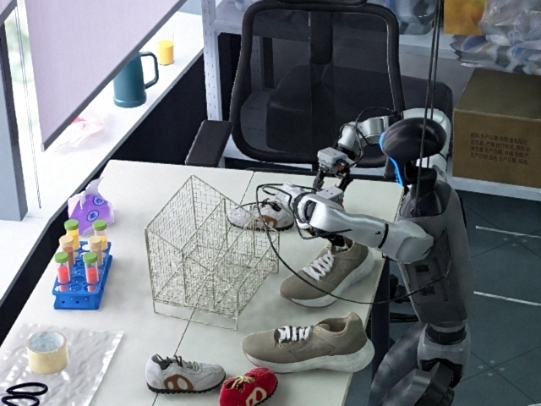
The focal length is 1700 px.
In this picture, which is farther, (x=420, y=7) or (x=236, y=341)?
(x=420, y=7)

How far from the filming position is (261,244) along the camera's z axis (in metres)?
4.038

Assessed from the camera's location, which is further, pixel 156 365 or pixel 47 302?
pixel 47 302

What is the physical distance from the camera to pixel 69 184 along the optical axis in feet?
16.564

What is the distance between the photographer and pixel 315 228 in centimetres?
358.1

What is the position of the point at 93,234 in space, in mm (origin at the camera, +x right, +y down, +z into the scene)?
(-443, 79, 4243)

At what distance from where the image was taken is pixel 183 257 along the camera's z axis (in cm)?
383.4

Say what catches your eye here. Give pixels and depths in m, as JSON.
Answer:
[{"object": "black scissors", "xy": [29, 394], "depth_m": 3.680}, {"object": "small red shoe", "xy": [249, 393], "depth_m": 3.591}, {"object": "large grey brown shoe", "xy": [295, 354], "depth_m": 3.699}, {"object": "small grey shoe", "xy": [160, 375], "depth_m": 3.657}, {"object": "beige tape roll", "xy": [46, 353], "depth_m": 3.718}, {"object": "blue tube rack", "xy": [95, 298], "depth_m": 3.993}]

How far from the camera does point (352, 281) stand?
399.6cm

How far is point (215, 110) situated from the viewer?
5560 millimetres

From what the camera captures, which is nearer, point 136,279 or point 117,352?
point 117,352

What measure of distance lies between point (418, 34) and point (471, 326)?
0.915 metres

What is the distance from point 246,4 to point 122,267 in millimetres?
1529

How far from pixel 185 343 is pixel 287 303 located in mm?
276

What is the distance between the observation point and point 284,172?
5068 millimetres

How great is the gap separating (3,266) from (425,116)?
1587mm

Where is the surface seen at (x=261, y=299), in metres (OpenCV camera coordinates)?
(-0.021, 0.227, 3.973)

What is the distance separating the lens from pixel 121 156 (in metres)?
5.318
